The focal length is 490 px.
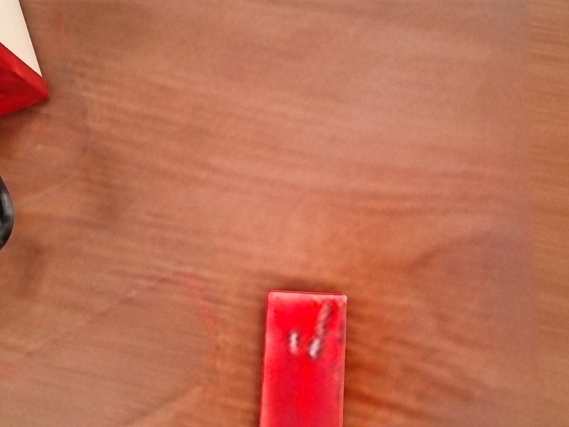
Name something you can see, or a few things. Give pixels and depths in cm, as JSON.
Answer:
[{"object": "red block", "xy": [305, 340], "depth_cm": 16.4}]

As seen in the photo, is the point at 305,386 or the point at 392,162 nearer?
the point at 305,386

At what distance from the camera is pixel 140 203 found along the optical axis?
0.622 ft

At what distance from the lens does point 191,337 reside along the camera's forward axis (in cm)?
18.1

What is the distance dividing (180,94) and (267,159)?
4.4cm

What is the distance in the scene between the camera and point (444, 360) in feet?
0.58

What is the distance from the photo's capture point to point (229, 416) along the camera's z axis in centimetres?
17.7

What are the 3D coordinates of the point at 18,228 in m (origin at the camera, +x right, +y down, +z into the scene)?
(-0.103, 0.006, 0.190)

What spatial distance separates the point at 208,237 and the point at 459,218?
0.311ft

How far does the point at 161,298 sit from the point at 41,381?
0.05 m

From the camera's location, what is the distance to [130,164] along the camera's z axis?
7.55 inches

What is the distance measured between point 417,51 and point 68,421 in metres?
0.19

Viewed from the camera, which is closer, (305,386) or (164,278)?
(305,386)

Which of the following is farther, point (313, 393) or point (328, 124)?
point (328, 124)

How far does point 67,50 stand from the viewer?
0.20m

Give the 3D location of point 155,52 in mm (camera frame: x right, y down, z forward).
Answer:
(-52, -65, 198)

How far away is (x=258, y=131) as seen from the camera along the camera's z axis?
192 millimetres

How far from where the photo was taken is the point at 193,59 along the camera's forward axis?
7.77 inches
